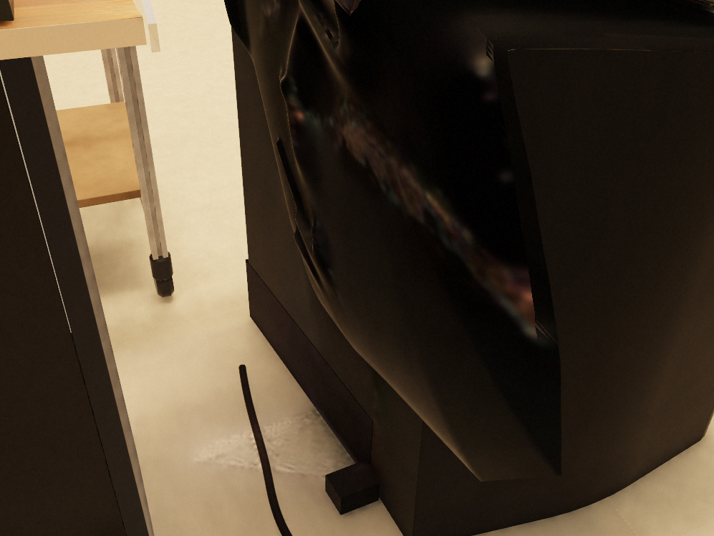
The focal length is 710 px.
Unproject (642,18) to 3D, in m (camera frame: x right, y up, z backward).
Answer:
(0.155, 0.135, -0.383)

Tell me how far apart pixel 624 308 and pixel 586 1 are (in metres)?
0.287

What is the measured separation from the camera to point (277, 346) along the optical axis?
910 mm

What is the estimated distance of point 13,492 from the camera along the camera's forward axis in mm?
429

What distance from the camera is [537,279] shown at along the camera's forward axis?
0.406 m

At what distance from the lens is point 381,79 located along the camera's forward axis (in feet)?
1.473

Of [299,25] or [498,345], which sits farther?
[299,25]

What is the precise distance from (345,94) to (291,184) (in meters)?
0.155

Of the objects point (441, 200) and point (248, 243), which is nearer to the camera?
point (441, 200)

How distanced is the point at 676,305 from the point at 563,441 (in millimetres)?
163

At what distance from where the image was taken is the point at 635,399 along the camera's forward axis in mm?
676

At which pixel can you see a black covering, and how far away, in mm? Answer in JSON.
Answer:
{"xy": [370, 166], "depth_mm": 495}

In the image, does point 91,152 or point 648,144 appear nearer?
point 648,144

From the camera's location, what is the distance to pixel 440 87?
0.405 m

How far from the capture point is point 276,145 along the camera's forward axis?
654mm

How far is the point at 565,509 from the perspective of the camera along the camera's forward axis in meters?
0.742

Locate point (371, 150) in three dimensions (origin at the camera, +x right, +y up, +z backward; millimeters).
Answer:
(10, 81, -487)

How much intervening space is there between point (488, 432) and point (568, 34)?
262 mm
